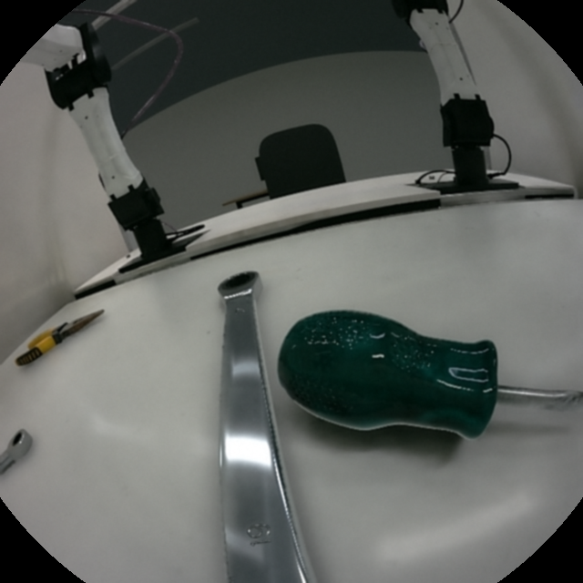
Of the two, point (259,296) and the large silver ratchet wrench at (250,555), the one nearest the camera is the large silver ratchet wrench at (250,555).
In this image, the depth of the green short screwdriver at (384,384) is roughly 1.9 inches.
Seen from the camera, point (416,311) lies at a depth of 4.3 inches.
